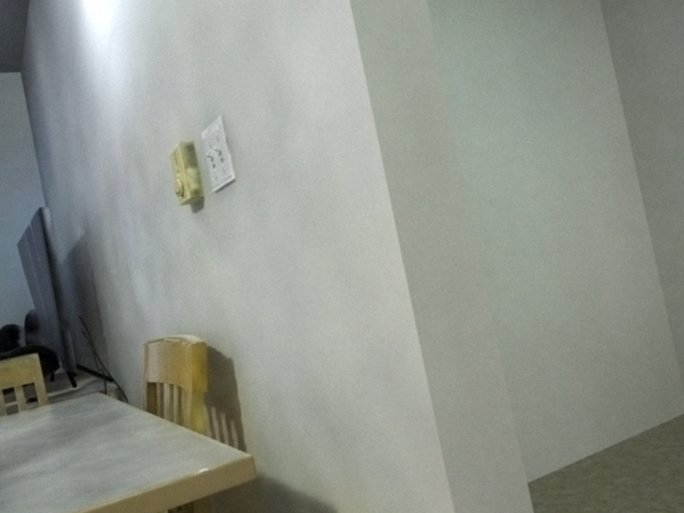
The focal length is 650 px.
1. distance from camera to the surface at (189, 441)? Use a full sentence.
The image puts the surface at (189, 441) at a depth of 1.02 m.
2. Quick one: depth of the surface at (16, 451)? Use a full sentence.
The z-distance from the camera to the surface at (16, 451) is 1.20 m.
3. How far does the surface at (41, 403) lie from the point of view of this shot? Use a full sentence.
The range from the camera to the surface at (41, 403) is 2.17 m.
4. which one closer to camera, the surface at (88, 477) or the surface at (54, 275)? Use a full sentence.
Comparing the surface at (88, 477) with the surface at (54, 275), the nearer to the camera is the surface at (88, 477).
